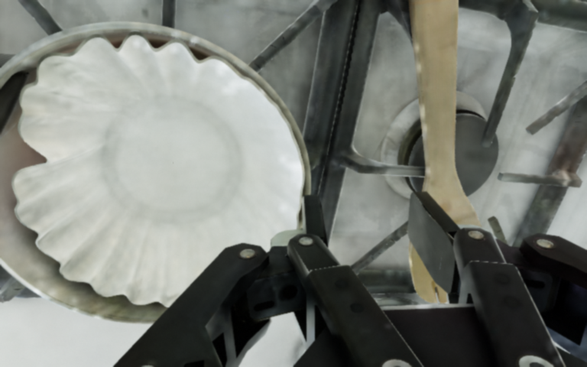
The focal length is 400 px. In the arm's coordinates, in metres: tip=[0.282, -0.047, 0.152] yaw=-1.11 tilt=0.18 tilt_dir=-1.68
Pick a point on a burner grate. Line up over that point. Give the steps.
Burner grate: pixel (326, 79)
Spot straight below the gripper: (297, 111)
Gap right in the image ≈ 0.013 m
Gap up in the image ≈ 0.031 m
Image right, in the arm's axes = (cos(yaw), sin(yaw)) = (cos(-1.11), sin(-1.11)) = (0.445, -0.896)
Image up, in the arm's axes = (-sin(yaw), cos(yaw)) = (0.896, 0.445)
Move = gap right × image right + gap up × image up = 0.013 × (0.445, -0.896) + 0.031 × (0.896, 0.445) = (0.034, 0.002) m
Goal = tip + move = (0.282, -0.047) + (0.034, 0.002) = (0.316, -0.045) m
Length of the move = √(0.034² + 0.002²) = 0.034 m
Already lined up (within 0.02 m)? 0.034 ≥ 0.02, so no
